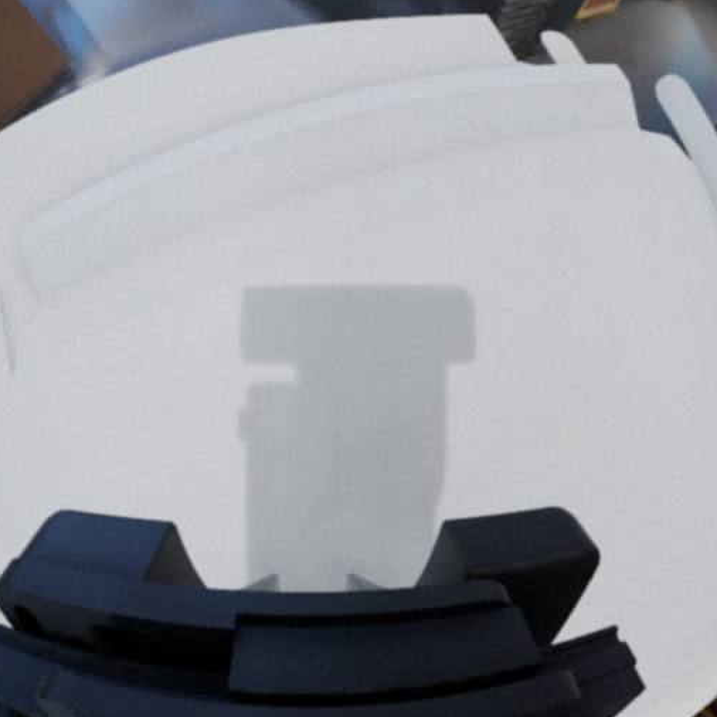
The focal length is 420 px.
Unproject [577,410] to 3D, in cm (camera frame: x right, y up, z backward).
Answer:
(10.4, -2.4, -17.9)

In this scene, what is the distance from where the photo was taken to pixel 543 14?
0.828 metres

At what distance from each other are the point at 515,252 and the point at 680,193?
0.458 feet

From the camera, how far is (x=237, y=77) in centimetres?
18.0

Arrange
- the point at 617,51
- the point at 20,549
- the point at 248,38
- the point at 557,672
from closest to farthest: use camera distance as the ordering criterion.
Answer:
the point at 557,672, the point at 20,549, the point at 248,38, the point at 617,51

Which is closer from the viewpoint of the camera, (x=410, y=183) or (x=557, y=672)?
(x=557, y=672)

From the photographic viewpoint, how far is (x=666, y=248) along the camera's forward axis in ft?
0.620

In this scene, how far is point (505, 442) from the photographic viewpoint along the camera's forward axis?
175mm

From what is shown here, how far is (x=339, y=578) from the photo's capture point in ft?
0.546

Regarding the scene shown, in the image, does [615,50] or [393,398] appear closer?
[393,398]

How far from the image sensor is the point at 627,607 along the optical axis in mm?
175

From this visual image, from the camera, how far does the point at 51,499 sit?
158mm

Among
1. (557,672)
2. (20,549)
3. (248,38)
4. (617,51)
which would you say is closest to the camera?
(557,672)

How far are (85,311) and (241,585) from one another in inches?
5.81

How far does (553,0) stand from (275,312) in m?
1.250

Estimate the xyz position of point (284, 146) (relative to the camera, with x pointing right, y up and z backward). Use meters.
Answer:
(-0.031, 0.094, -0.166)

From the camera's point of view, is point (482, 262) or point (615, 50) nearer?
point (482, 262)

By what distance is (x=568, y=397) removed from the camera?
0.586ft

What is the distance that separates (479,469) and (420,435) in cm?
3.2

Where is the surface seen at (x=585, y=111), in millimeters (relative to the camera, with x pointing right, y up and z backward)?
(134, 138, -185)

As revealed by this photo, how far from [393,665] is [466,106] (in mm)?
214

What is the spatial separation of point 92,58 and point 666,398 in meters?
1.704

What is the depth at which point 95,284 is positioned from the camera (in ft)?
0.547
